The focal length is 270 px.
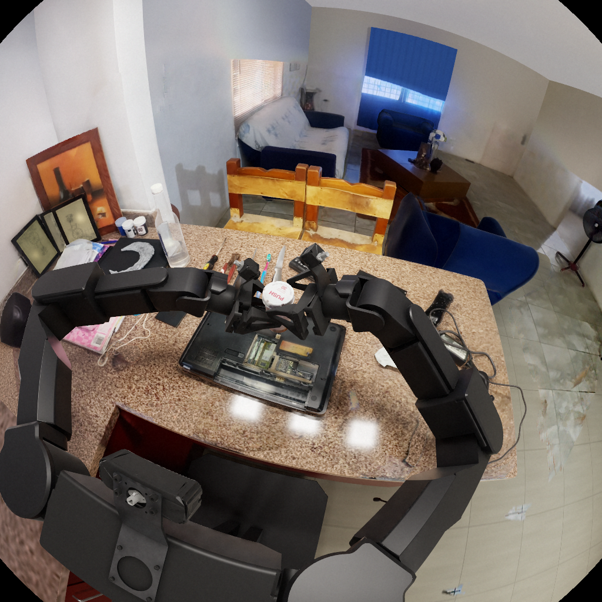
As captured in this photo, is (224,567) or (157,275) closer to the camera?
(224,567)

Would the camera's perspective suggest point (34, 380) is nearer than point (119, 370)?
Yes

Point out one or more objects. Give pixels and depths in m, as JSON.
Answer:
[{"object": "black framed pictures", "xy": [34, 234], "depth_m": 0.670}, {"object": "wooden chair", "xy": [353, 202], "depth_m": 1.114}, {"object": "wooden framed orange painting", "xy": [83, 152], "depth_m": 0.640}, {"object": "clear bottle", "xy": [166, 220], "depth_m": 0.648}]

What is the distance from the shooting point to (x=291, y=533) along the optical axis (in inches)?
32.29

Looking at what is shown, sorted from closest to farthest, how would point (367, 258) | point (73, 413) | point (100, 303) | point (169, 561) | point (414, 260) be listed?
point (169, 561), point (100, 303), point (73, 413), point (367, 258), point (414, 260)

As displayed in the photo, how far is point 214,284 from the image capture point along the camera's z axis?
17.82 inches

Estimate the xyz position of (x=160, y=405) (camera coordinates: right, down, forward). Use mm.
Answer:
(-312, 233, 521)

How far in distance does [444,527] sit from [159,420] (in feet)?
1.844

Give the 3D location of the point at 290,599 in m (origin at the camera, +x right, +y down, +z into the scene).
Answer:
(-0.009, 0.269, 0.139)

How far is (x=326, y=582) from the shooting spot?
6.19 inches

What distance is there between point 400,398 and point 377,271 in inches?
15.96

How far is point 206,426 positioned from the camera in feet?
1.660

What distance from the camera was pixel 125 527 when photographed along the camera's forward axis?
15.8 cm

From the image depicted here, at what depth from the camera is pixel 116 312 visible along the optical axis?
1.433 feet

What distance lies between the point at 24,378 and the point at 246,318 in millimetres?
409

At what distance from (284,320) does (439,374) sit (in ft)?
0.879

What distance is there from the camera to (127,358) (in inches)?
22.94

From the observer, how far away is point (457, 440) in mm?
371
